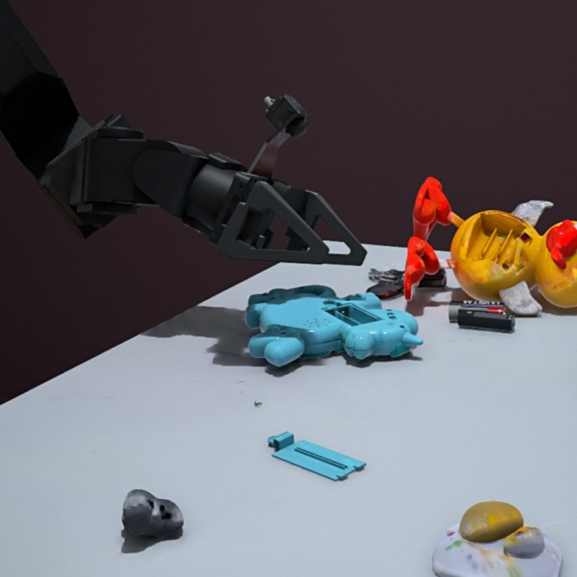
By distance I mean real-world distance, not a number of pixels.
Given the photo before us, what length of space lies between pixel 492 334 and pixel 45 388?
15.12 inches

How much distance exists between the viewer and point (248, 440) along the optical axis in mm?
755

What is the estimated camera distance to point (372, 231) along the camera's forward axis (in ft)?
7.900

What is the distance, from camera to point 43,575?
603mm

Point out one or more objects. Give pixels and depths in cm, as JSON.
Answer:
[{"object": "yellow toy duck", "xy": [482, 250], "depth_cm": 100.3}, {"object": "turquoise battery cover", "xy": [299, 456], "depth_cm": 72.3}, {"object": "turquoise toy animal", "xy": [307, 315], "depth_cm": 92.8}]

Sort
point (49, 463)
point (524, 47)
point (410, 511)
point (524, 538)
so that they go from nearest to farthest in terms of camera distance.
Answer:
point (524, 538) → point (410, 511) → point (49, 463) → point (524, 47)

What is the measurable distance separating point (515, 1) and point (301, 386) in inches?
58.73

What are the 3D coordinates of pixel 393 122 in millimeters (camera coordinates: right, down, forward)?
(228, -362, 2309)

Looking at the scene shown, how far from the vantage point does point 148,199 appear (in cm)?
93.7

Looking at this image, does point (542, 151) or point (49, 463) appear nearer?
point (49, 463)

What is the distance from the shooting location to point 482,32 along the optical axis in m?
2.161

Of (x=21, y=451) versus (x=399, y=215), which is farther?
(x=399, y=215)

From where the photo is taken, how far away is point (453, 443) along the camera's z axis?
73.2 centimetres

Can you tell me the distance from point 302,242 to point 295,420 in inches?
9.12

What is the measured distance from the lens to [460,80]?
2211mm

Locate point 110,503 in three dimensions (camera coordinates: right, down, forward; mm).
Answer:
(-112, 136, 678)

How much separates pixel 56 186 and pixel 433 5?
4.312 ft

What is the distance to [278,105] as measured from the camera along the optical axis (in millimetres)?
907
